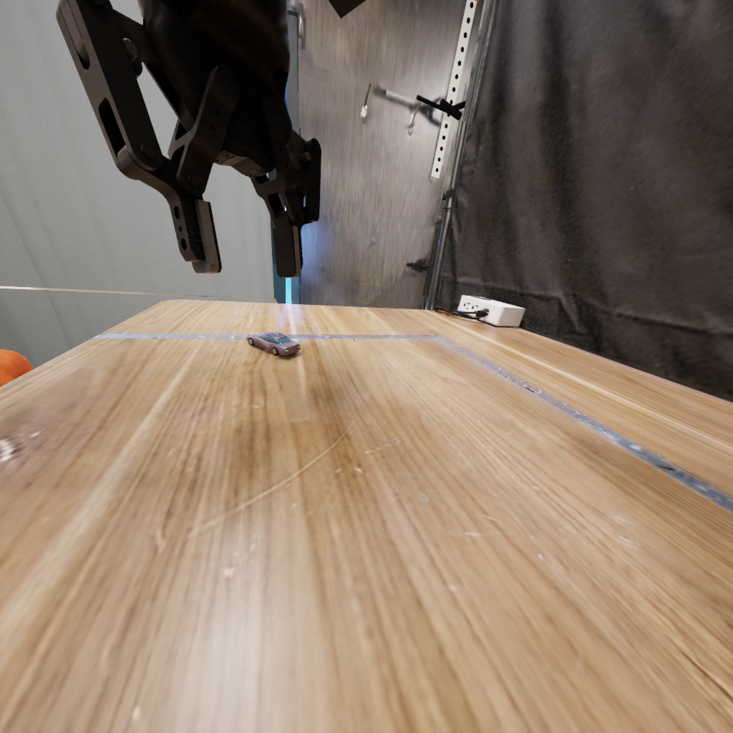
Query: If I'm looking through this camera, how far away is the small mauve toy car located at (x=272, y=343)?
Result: 11.1 inches.
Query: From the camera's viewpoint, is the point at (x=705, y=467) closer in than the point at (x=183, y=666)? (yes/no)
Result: No.
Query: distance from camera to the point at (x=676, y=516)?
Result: 5.6 inches.
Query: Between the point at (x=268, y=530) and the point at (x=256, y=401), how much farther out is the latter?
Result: 3.4 inches.
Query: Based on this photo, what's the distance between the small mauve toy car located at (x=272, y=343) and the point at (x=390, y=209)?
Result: 67.5 inches.
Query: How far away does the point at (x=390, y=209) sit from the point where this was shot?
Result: 64.0 inches.
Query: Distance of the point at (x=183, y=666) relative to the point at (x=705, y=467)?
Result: 13.2 inches.
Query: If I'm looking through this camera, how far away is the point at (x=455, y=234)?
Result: 26.9 inches.
